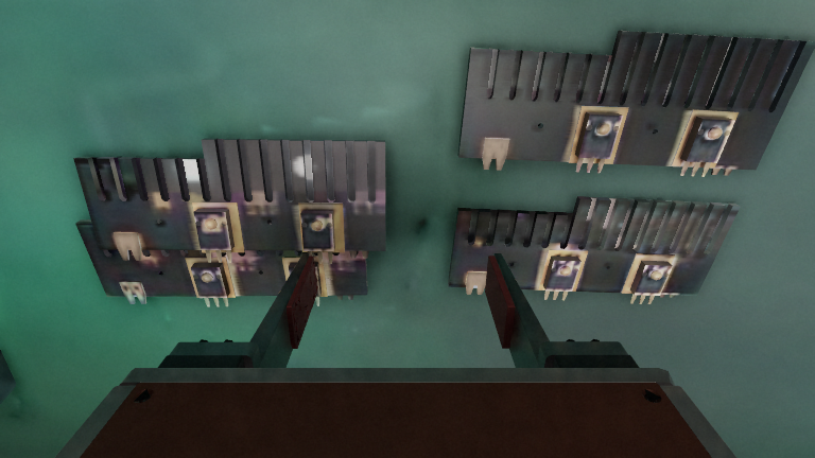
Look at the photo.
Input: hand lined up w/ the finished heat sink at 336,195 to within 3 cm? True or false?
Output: False
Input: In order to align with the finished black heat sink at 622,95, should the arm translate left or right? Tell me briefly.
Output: Going by the photo, right.
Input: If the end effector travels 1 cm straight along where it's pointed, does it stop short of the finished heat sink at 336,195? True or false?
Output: True
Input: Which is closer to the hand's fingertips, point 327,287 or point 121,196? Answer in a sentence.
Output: It would be point 327,287.
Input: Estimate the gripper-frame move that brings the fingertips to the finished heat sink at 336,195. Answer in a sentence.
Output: It's 3.4 cm left, 3.3 cm up and 2.2 cm forward in the gripper's frame.
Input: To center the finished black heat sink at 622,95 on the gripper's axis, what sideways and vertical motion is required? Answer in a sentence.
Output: Aligning the claw with the finished black heat sink at 622,95 in the gripper's own frame takes 10.5 cm right and 8.1 cm up.
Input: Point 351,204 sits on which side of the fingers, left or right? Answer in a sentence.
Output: For point 351,204, it's left.
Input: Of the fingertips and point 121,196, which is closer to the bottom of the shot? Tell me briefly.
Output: The fingertips are closer to the bottom edge than point 121,196.
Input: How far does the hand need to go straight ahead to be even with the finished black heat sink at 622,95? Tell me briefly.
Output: Estimated 2.9 cm.
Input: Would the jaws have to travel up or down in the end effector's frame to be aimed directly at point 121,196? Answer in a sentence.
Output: In the gripper's own frame, the vertical direction toward point 121,196 is up.
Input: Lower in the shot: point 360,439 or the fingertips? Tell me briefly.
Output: In the shot, point 360,439 appears lower than the fingertips.
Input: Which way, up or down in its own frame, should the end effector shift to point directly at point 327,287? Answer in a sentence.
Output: In the end effector's frame, the vertical direction toward point 327,287 is down.
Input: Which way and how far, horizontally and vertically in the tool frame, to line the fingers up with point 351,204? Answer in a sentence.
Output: The alignment correction needed for point 351,204 in the gripper frame is 2.6 cm left and 2.8 cm up.
